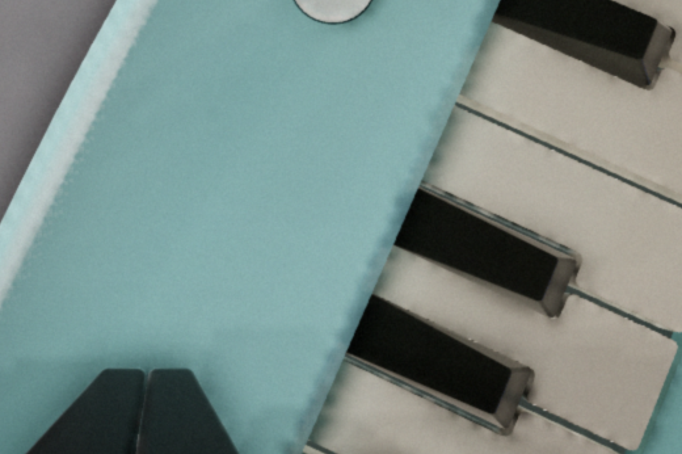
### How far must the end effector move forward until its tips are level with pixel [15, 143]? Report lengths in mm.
approx. 51 millimeters

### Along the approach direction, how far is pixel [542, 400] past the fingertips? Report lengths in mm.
approx. 14 millimeters

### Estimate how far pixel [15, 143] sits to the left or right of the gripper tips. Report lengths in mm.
left by 23 millimeters

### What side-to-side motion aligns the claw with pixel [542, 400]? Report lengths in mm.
right by 45 millimeters

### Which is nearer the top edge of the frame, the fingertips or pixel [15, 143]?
pixel [15, 143]

